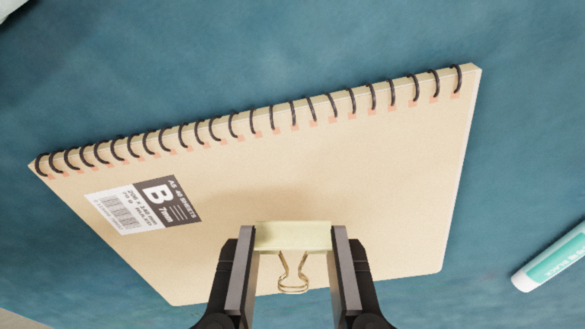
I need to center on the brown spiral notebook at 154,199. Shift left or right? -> Left.
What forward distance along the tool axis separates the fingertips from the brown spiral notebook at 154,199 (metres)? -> Approximately 0.035 m.
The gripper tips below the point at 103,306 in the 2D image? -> No.
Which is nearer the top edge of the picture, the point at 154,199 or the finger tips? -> The point at 154,199.
